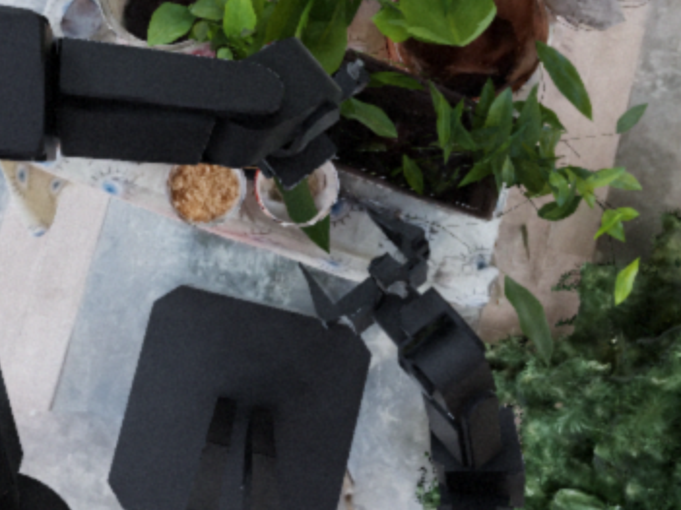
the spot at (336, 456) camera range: 136.8 cm
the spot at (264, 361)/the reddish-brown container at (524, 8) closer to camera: The reddish-brown container at (524, 8)
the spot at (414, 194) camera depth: 71.7 cm
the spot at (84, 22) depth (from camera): 74.6 cm
